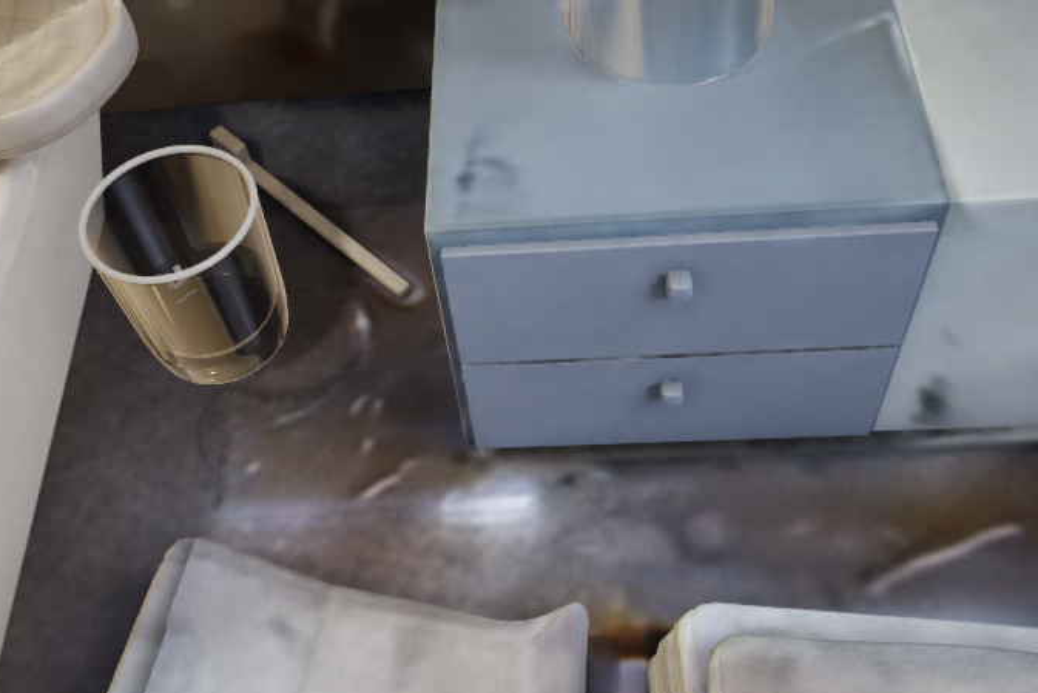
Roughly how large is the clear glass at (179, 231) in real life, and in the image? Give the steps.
Real size ≈ 10.4 cm
Edges: (131, 160), (267, 361)
Size in pixels = sqrt((267 - 131)^2 + (361 - 160)^2) = 243 px
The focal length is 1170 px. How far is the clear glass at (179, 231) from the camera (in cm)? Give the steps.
Distance = focal length * real size / size in pixels = 1170 * 10.4 / 243 = 50.1 cm
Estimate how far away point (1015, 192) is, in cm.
36.4
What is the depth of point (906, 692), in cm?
34.2
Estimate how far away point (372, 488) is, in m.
0.492
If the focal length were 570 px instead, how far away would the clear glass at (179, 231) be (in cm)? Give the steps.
Distance = focal length * real size / size in pixels = 570 * 10.4 / 243 = 24.4 cm
